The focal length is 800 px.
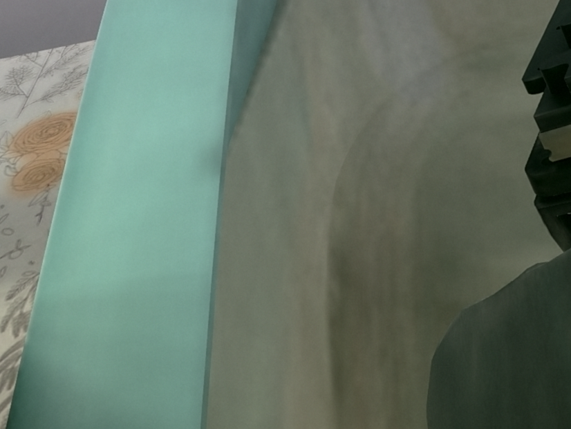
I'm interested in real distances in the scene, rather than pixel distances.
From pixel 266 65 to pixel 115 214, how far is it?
133 millimetres

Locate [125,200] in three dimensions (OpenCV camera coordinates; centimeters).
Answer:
(-1.4, -0.1, 7.2)

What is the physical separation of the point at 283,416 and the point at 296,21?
12.0 centimetres

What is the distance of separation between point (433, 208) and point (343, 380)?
94 millimetres

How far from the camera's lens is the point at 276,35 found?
0.690ft

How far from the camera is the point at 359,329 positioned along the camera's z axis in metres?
0.24

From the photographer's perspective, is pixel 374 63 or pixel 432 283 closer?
pixel 432 283

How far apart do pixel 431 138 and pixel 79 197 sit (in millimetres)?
263

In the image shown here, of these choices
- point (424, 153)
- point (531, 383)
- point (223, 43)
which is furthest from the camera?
point (424, 153)

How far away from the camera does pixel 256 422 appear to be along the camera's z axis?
149 mm

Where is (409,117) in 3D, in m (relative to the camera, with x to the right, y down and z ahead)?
(0.051, -0.040, 0.332)

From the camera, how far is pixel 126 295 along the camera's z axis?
0.07 metres

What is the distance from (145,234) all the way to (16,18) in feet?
1.82

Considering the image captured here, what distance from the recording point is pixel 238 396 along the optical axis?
144 mm

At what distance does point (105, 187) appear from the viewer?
2.92 inches

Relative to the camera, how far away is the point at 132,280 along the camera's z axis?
2.61 inches

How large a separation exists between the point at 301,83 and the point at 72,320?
174mm

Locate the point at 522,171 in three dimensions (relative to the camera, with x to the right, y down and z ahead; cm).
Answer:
(8.7, -1.6, 29.4)

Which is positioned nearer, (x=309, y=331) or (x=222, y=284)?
(x=222, y=284)

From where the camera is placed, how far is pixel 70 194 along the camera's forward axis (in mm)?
77

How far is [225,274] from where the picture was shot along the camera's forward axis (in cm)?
15.2

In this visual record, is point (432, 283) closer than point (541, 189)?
No

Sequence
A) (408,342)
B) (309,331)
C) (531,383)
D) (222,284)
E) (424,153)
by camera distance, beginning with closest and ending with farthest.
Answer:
1. (531,383)
2. (222,284)
3. (309,331)
4. (408,342)
5. (424,153)
